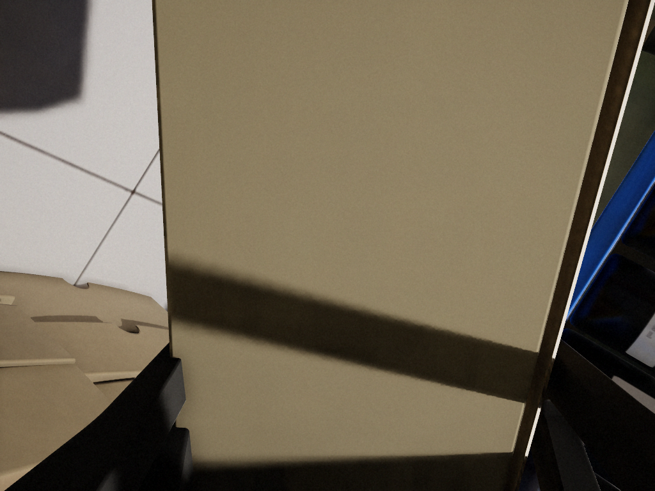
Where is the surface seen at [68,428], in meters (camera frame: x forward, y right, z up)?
(0.276, -0.128, -0.090)

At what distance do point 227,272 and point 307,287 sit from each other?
14 millimetres

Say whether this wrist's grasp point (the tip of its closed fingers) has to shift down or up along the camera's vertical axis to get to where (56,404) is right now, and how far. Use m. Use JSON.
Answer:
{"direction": "down", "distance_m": 0.060}

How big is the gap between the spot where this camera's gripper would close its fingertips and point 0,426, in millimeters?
210

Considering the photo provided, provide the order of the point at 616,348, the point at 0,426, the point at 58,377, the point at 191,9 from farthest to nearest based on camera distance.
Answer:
1. the point at 616,348
2. the point at 58,377
3. the point at 0,426
4. the point at 191,9

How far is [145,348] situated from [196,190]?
39.8 cm

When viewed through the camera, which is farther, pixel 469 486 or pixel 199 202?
pixel 469 486

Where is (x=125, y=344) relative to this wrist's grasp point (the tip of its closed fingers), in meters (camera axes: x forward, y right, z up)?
(0.316, -0.165, -0.056)

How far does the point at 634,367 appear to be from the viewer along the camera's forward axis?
491 mm

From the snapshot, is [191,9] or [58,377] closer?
[191,9]

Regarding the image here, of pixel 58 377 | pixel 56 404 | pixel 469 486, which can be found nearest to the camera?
pixel 469 486

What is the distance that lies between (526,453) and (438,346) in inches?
1.16

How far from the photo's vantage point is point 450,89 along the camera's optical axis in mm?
82

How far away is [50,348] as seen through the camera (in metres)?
0.329

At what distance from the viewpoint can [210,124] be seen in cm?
8.6

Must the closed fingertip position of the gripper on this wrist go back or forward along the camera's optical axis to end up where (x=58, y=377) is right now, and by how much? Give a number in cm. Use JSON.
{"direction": "forward", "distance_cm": 18.9}

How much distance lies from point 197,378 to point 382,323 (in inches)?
1.42

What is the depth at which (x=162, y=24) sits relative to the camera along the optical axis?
0.263 ft

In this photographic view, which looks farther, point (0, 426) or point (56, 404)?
point (56, 404)

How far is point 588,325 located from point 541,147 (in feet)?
1.510

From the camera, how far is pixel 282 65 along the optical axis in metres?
0.082

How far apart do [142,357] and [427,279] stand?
15.16 inches

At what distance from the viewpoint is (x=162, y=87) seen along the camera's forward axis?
84 millimetres

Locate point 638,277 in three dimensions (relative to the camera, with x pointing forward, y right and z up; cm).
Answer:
(47.6, 26.4, -2.7)

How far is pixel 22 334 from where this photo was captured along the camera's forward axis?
326 mm

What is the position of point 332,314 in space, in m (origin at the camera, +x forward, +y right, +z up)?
(0.098, 0.001, -0.012)

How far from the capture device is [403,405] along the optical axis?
0.343 ft
